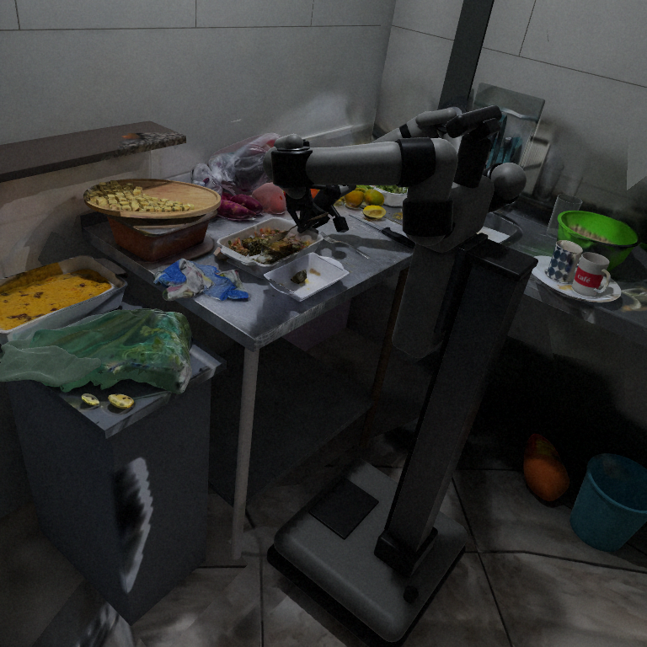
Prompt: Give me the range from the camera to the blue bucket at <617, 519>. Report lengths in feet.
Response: 6.6ft

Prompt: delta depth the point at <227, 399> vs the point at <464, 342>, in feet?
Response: 2.8ft

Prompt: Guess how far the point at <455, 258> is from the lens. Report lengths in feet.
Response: 4.0ft

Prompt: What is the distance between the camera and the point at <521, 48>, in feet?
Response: 6.7ft

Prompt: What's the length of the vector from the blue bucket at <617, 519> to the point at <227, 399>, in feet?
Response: 4.8ft

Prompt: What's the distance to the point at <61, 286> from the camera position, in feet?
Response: 4.9ft

